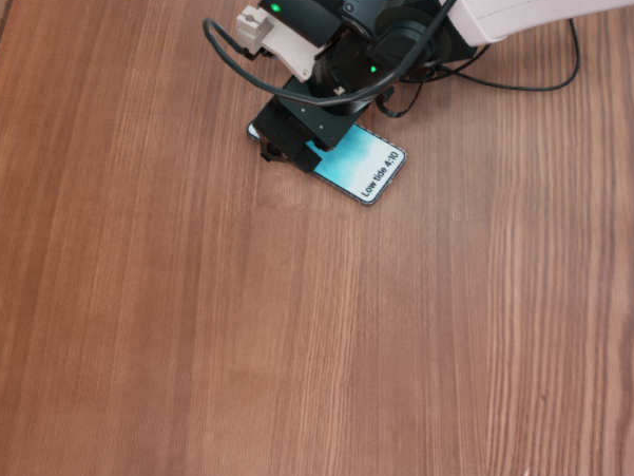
the black charger cable at column 436, row 78 observed depth: 92.9 cm
depth at pixel column 322, row 404: 78.3 cm
depth reading for pixel column 21, row 207: 86.3 cm
pixel column 299, row 387 depth value: 79.0 cm
pixel column 298, row 124 depth: 79.2 cm
depth at pixel column 7, row 243: 84.5 cm
